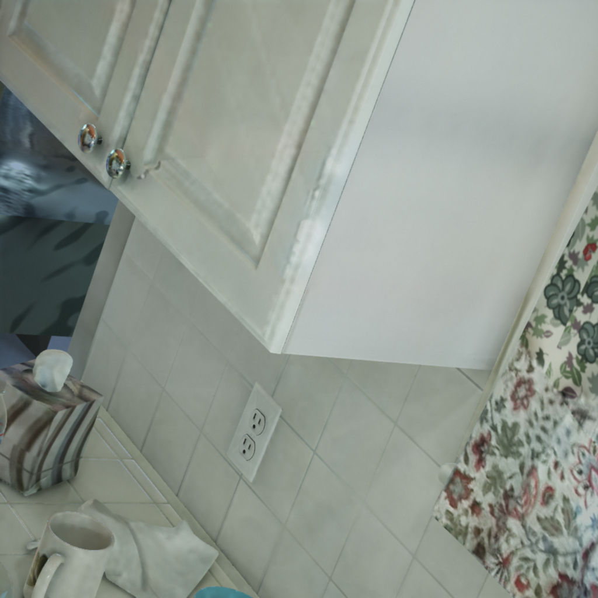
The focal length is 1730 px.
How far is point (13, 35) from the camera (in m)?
2.20
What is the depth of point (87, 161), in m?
2.02
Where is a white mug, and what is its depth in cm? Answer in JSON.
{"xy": [84, 559], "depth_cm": 199.8}
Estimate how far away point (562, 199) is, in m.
1.82
